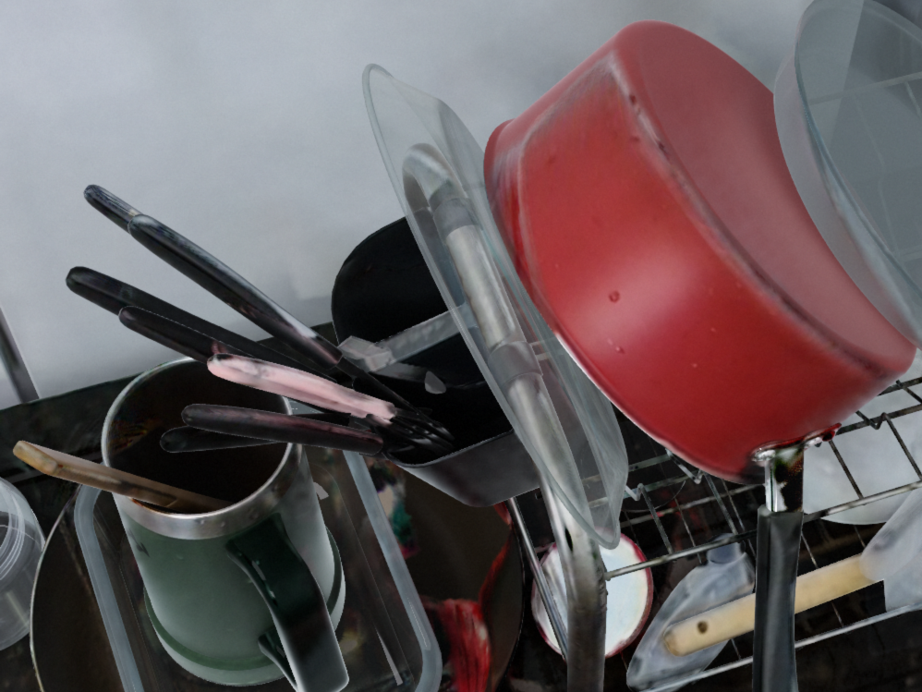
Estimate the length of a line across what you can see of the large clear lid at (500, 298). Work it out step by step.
Actual size ~ 21.3 cm
Edge pixels: (383, 67), (620, 536)
Size in pixels = sqrt((620 - 383)**2 + (536 - 67)**2) = 525 px
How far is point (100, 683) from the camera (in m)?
0.937
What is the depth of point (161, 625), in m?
0.923
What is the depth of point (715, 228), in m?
0.682
